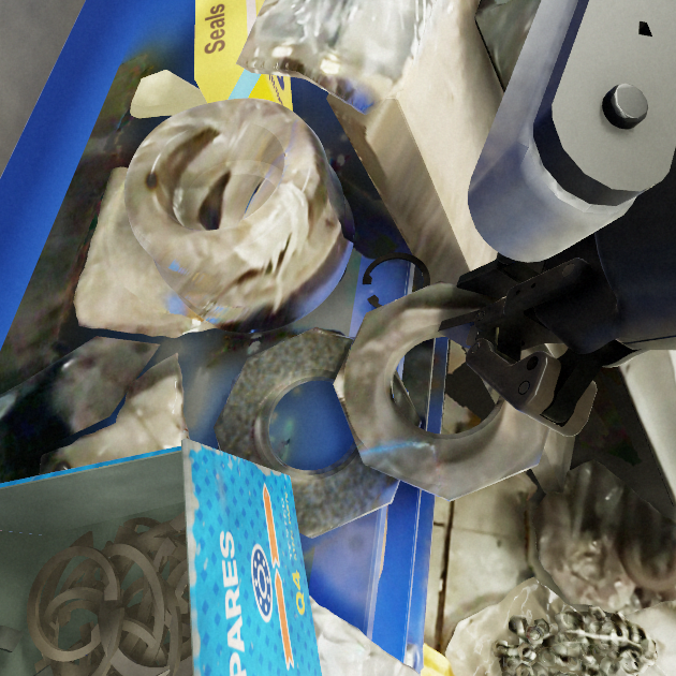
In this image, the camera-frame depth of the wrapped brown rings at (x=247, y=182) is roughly 14.3 inches.
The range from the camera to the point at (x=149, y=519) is 10.0 inches.
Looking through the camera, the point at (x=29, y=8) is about 22.5 inches away.
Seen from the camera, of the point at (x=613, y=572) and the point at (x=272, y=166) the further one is the point at (x=613, y=572).
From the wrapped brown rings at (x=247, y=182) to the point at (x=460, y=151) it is 5.7 inches.
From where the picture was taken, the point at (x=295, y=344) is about 12.7 inches away.
